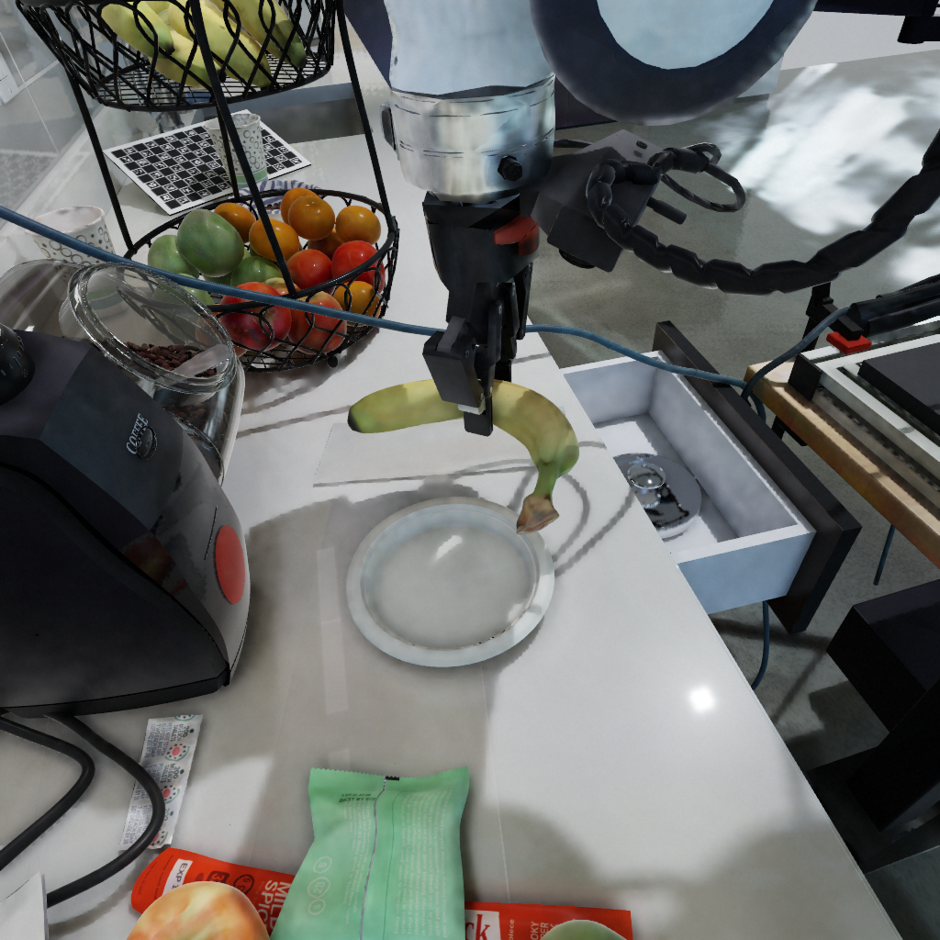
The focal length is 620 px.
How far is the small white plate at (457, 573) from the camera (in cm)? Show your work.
Actual size ≈ 14.9 cm
Opposite edges: (346, 581), (554, 581)
Apparent size = 554 - 346 = 208 px
Depth = focal length × actual size / apparent size = 620 × 14.9 / 208 = 44.4 cm
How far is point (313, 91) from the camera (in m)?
1.719
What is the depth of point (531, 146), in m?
0.327
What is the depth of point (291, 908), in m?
0.296
